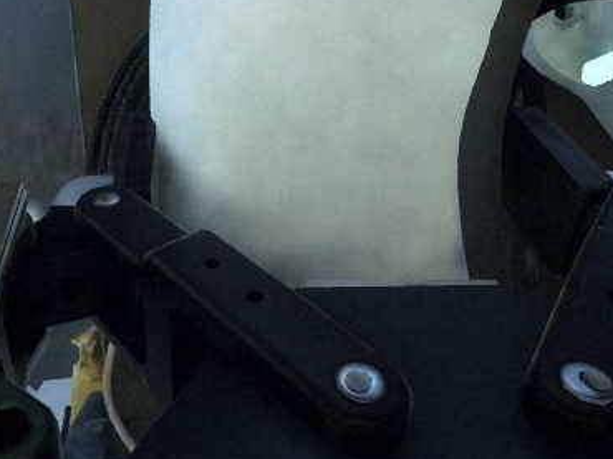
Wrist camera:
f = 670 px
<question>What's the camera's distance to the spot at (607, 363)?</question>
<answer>~88 mm</answer>
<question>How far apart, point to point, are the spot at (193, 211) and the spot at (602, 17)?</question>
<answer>~222 mm</answer>
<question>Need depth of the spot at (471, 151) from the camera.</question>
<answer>~148 mm</answer>
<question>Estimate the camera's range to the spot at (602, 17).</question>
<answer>~291 mm</answer>
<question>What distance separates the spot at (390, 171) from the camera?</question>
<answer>~144 mm</answer>
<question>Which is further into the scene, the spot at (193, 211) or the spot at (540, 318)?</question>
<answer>the spot at (193, 211)</answer>
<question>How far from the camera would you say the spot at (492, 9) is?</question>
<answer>~149 mm</answer>
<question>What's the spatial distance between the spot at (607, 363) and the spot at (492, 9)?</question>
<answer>~87 mm</answer>
